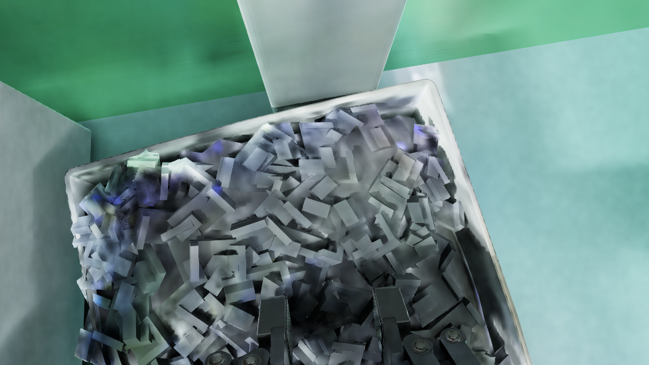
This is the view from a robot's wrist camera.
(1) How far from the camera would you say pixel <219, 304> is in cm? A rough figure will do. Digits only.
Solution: 18
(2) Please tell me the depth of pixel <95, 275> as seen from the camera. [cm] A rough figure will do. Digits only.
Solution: 18
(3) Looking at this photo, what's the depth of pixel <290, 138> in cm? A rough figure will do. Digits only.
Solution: 20
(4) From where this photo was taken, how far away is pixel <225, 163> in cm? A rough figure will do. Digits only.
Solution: 19
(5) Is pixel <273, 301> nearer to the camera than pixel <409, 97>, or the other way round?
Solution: pixel <273, 301>
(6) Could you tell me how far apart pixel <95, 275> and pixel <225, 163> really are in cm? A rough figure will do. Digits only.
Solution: 6
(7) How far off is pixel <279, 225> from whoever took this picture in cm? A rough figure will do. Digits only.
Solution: 19
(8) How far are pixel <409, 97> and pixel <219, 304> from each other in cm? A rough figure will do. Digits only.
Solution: 11
